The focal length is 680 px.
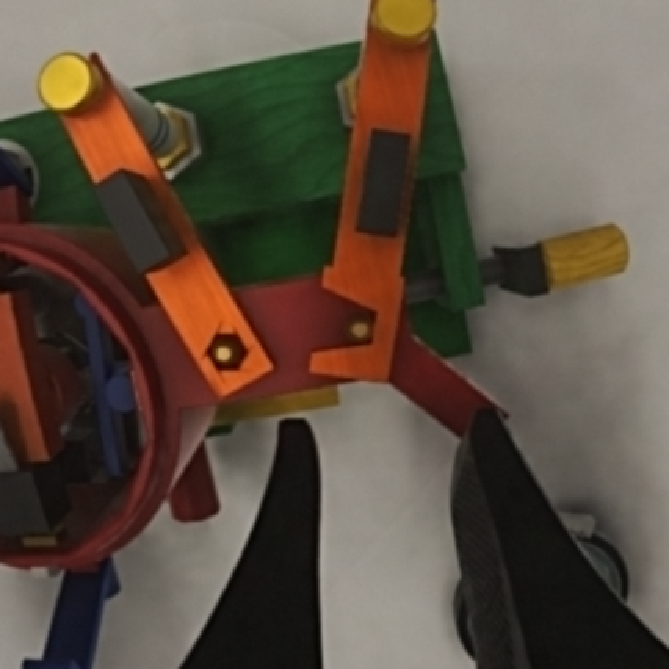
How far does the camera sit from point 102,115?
0.123m

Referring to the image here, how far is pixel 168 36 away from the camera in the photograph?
26.0 centimetres

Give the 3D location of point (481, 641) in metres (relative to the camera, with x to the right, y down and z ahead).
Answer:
(0.024, 0.052, 0.104)

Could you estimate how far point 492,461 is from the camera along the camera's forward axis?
0.106 m

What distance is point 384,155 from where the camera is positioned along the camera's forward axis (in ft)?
0.365

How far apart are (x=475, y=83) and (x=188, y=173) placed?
0.133 m

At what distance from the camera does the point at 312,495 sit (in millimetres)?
100

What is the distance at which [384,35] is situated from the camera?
0.376ft

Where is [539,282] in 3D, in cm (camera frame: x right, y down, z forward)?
(6.5, -1.5, 20.6)

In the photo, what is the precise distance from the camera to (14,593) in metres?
0.297

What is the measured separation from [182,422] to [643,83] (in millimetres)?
247

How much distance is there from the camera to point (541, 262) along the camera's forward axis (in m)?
0.205

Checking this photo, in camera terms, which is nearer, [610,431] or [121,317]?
[121,317]

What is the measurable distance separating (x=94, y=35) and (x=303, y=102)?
4.81 inches

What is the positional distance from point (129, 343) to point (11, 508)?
48mm
